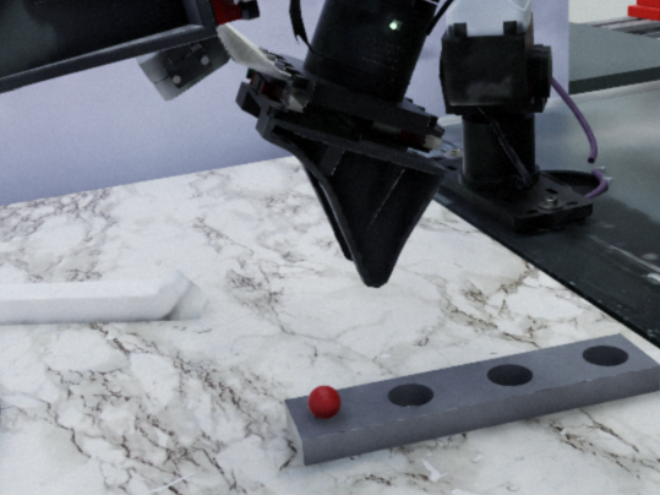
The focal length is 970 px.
**Question:** From the camera, how far is the ball?
**Answer:** 51.0 cm

**Question:** Next: overall length of the long grey block at column 437, row 396.
**Answer:** 20.6 cm

**Question:** Hey, how wide's the ball?
**Answer:** 1.8 cm

**Question:** Depth to the long grey block at column 437, row 396, please.
**Answer:** 52.6 cm

